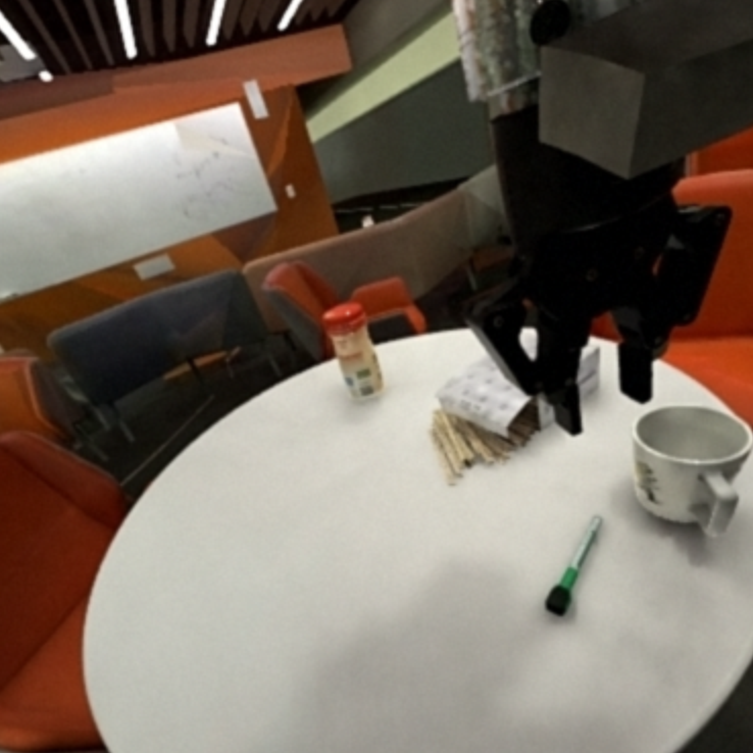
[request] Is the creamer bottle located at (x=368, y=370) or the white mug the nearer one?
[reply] The white mug, it seems.
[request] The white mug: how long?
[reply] Roughly 11.9 centimeters at its longest.
